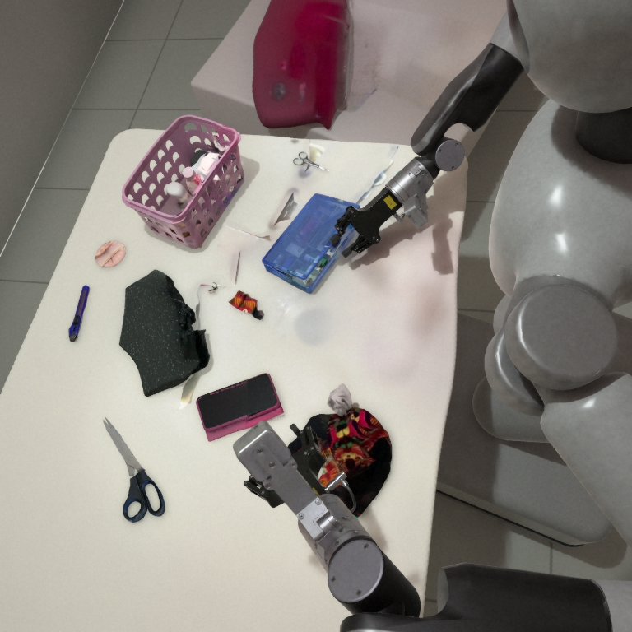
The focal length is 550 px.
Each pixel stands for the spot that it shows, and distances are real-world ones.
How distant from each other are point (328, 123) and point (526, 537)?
1327 mm

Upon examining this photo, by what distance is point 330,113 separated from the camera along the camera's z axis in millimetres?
1597

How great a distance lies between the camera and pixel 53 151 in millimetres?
2456

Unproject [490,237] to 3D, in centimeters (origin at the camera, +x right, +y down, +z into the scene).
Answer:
(22.1, -10.0, 69.1)

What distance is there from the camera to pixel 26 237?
89.23 inches

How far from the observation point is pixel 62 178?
2.379 meters

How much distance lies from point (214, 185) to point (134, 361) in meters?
0.397

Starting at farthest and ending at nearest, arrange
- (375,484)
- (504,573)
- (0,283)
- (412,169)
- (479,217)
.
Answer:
(0,283), (479,217), (412,169), (375,484), (504,573)

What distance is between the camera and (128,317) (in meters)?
1.127

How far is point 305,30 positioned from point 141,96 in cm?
113.4

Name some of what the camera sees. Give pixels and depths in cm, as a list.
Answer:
- black speckled cloth [171,350]: 105.2 cm
- pink disc [114,253]: 121.8 cm
- phone [249,396]: 102.8 cm
- large black handled scissors [139,483]: 99.4 cm
- pink plastic basket [185,155]: 125.5 cm
- patterned cloth offcut [248,307]: 111.6 cm

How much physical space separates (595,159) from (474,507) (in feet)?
3.909

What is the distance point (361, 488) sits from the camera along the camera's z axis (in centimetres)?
93.3

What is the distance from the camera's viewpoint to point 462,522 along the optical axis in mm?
1605

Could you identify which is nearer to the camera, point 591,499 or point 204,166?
point 204,166

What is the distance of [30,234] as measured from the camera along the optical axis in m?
2.272

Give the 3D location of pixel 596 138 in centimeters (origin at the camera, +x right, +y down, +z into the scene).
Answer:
(27.8, -17.6, 54.2)
